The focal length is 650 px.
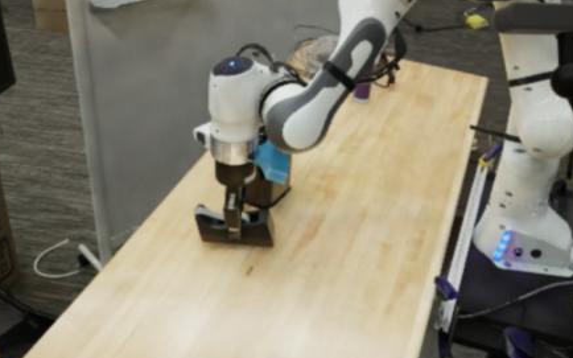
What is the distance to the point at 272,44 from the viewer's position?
7.772ft

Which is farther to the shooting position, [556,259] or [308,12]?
[308,12]

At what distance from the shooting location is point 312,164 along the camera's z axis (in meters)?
1.541

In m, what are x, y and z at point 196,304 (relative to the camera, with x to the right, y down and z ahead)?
(-0.161, 0.224, 1.166)

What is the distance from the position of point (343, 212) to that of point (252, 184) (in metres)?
0.208

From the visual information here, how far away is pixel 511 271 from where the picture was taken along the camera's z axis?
132.3 cm

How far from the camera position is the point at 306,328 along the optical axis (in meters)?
1.136

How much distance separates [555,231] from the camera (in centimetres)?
130.6

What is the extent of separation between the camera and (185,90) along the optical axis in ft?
7.185

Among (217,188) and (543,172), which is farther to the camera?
(217,188)

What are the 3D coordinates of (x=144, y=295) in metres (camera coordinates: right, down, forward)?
(-0.255, 0.209, 1.177)

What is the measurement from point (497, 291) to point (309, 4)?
4.789 ft

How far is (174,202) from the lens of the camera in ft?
4.573

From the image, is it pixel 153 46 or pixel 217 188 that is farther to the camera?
pixel 153 46

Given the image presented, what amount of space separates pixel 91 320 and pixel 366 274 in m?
0.507

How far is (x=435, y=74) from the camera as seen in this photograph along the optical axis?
6.463ft

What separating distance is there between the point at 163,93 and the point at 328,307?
1181 mm
